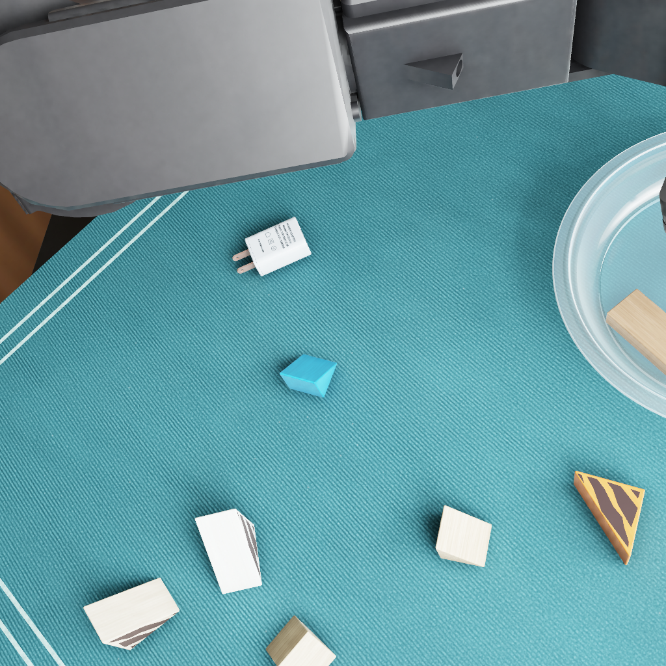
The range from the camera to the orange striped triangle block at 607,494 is 0.525 m.
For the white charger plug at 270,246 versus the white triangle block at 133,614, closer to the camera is the white triangle block.
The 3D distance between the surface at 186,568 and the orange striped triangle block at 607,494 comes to 0.278 m.
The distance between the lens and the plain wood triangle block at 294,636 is 0.541 m.
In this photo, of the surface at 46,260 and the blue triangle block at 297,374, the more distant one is the surface at 46,260.
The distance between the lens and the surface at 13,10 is 0.370 m.
